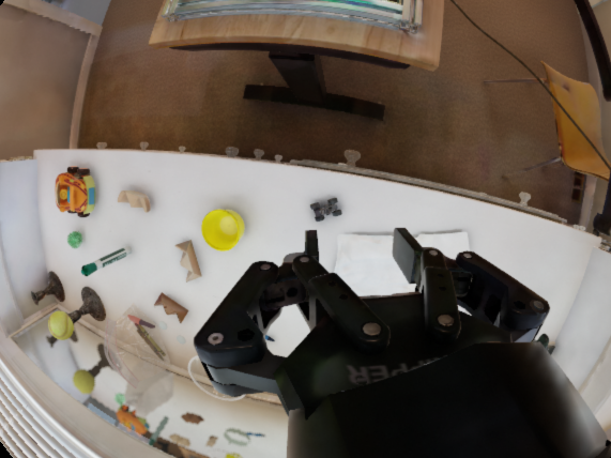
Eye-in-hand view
how much do we shift the wrist sideways to center the fingers on the yellow small cup at [225, 226]
=> 15.3 centimetres to the left
how much do we shift the wrist sideways to center the fingers on pixel [385, 24]
=> 10.6 centimetres to the right
how much do we shift the wrist sideways to center the fingers on pixel [400, 37]
=> 13.5 centimetres to the right
how much do we shift the wrist sideways to center the fingers on pixel [309, 23]
=> 2.6 centimetres to the left
